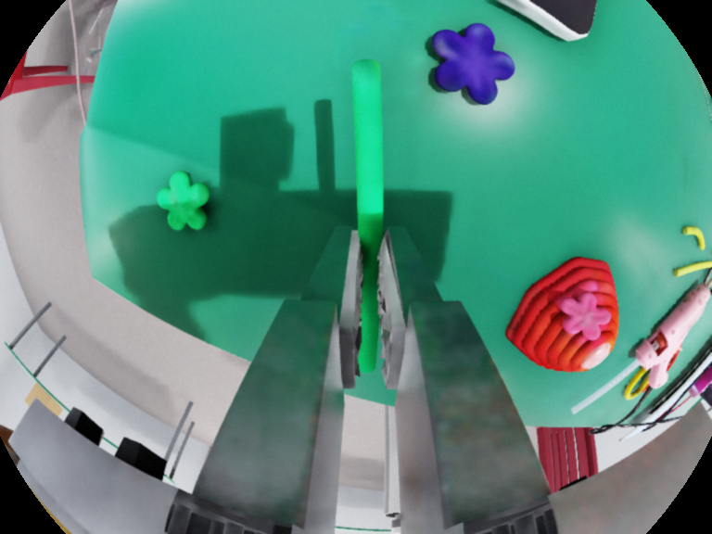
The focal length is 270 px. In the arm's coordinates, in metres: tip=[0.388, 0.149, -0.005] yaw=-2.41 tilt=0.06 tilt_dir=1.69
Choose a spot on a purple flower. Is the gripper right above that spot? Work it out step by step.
Purple flower: pixel (477, 52)
Going straight down, the gripper lands at: (372, 204)
Offset right in the picture ≈ 0.037 m
Offset up in the picture ≈ 0.064 m
Picture right, in the arm's axes = (cos(yaw), sin(yaw)) = (cos(-2.41), sin(-2.41)) = (-0.744, -0.668)
Picture up, in the arm's axes = (-sin(yaw), cos(yaw)) = (0.668, -0.744)
Move = offset right · picture right + offset up · picture up = 0.037 · (-0.744, -0.668) + 0.064 · (0.668, -0.744) = (0.015, -0.072) m
Goal = tip + move = (0.388, 0.149) + (0.015, -0.072) = (0.403, 0.077) m
Distance to move = √(0.015² + (-0.072)²) = 0.074 m
Lined up (within 0.02 m)? 0.074 ≥ 0.02, so no
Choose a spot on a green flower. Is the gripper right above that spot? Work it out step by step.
Green flower: pixel (174, 197)
Going straight down, the gripper lands at: (372, 204)
Offset right in the picture ≈ -0.092 m
Offset up in the picture ≈ 0.010 m
Picture right, in the arm's axes = (cos(yaw), sin(yaw)) = (cos(-2.41), sin(-2.41)) = (-0.744, -0.668)
Picture up, in the arm's axes = (-sin(yaw), cos(yaw)) = (0.668, -0.744)
Move = offset right · picture right + offset up · picture up = -0.092 · (-0.744, -0.668) + 0.010 · (0.668, -0.744) = (0.075, 0.054) m
Goal = tip + move = (0.388, 0.149) + (0.075, 0.054) = (0.463, 0.203) m
Distance to move = √(0.075² + 0.054²) = 0.092 m
Lined up (within 0.02 m)? 0.092 ≥ 0.02, so no
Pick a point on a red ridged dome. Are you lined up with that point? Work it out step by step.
Red ridged dome: pixel (565, 301)
Going straight down, the gripper lands at: (372, 204)
Offset right in the picture ≈ 0.097 m
Offset up in the picture ≈ -0.035 m
Picture right, in the arm's axes = (cos(yaw), sin(yaw)) = (cos(-2.41), sin(-2.41)) = (-0.744, -0.668)
Picture up, in the arm's axes = (-sin(yaw), cos(yaw)) = (0.668, -0.744)
Move = offset right · picture right + offset up · picture up = 0.097 · (-0.744, -0.668) + (-0.035) · (0.668, -0.744) = (-0.096, -0.039) m
Goal = tip + move = (0.388, 0.149) + (-0.096, -0.039) = (0.292, 0.110) m
Distance to move = √((-0.096)² + (-0.039)²) = 0.104 m
Lined up (within 0.02 m)? 0.104 ≥ 0.02, so no
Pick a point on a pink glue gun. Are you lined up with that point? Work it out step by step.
Pink glue gun: pixel (649, 357)
Going straight down, the gripper lands at: (372, 204)
Offset right in the picture ≈ 0.261 m
Offset up in the picture ≈ -0.108 m
Picture right, in the arm's axes = (cos(yaw), sin(yaw)) = (cos(-2.41), sin(-2.41)) = (-0.744, -0.668)
Picture up, in the arm's axes = (-sin(yaw), cos(yaw)) = (0.668, -0.744)
Move = offset right · picture right + offset up · picture up = 0.261 · (-0.744, -0.668) + (-0.108) · (0.668, -0.744) = (-0.266, -0.094) m
Goal = tip + move = (0.388, 0.149) + (-0.266, -0.094) = (0.122, 0.055) m
Distance to move = √((-0.266)² + (-0.094)²) = 0.282 m
Lined up (within 0.02 m)? 0.282 ≥ 0.02, so no
